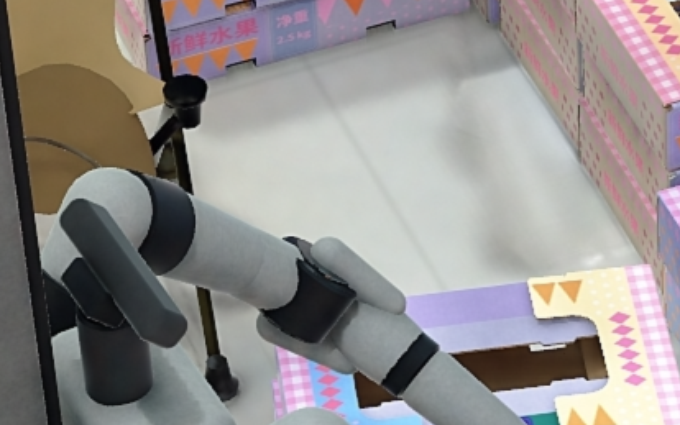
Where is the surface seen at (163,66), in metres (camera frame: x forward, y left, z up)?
(4.689, 0.187, 0.155)

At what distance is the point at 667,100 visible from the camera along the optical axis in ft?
15.08

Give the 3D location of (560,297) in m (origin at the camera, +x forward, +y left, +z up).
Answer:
(4.514, -0.226, -0.088)

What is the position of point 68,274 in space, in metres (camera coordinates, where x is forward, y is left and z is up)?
(3.744, 0.230, -0.053)

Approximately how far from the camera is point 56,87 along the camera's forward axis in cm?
452.4

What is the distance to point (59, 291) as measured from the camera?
3.90 metres

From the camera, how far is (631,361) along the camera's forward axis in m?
4.44

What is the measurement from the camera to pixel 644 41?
4.67 metres

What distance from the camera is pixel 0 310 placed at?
143.00 inches

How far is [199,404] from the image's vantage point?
3792 millimetres

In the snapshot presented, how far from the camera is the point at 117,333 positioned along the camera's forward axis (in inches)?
147.33

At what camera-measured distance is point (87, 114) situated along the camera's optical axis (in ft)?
14.73
